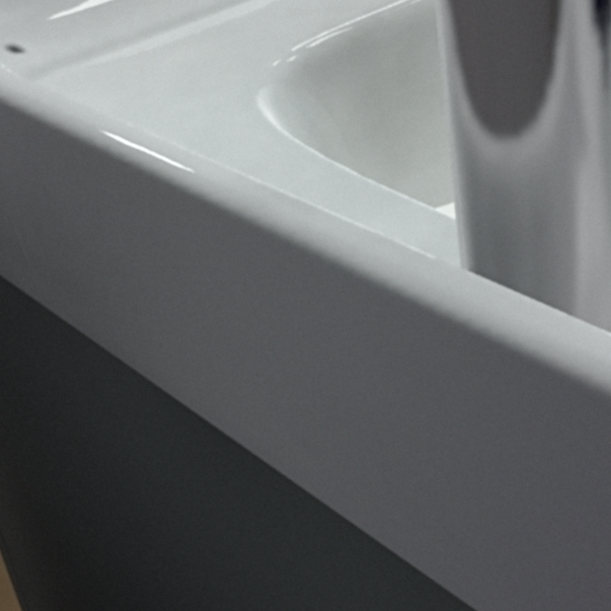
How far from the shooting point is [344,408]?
25.5 cm

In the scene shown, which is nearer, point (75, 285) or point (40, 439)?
point (75, 285)

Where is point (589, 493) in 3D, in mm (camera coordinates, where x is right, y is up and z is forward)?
(47, -31, 201)

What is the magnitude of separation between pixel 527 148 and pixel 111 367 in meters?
0.200

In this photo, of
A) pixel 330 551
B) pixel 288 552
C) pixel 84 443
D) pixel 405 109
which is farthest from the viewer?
pixel 405 109

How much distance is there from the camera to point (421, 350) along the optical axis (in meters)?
0.222

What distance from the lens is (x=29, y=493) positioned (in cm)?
55.3

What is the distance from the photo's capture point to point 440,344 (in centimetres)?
21.6

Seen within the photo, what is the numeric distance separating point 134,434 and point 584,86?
8.86 inches

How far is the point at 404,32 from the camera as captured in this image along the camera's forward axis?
0.549 m

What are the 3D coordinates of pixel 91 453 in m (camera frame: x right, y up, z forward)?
(-0.079, -0.054, 0.452)

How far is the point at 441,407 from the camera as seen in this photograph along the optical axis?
0.738 feet

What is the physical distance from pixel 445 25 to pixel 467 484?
8.7 centimetres

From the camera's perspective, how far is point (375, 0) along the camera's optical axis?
556mm

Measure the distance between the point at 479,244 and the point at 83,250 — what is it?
12.8 centimetres

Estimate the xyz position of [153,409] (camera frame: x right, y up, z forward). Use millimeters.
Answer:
(-47, -32, 380)

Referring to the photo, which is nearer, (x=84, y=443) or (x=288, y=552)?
(x=288, y=552)

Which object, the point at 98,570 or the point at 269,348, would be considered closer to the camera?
the point at 269,348

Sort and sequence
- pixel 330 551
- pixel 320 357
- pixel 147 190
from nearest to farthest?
pixel 320 357
pixel 147 190
pixel 330 551

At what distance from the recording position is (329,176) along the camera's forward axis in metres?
0.407

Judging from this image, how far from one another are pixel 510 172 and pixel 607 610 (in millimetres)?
83

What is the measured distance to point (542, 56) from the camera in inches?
8.74

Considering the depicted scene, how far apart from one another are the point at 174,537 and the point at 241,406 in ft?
0.448
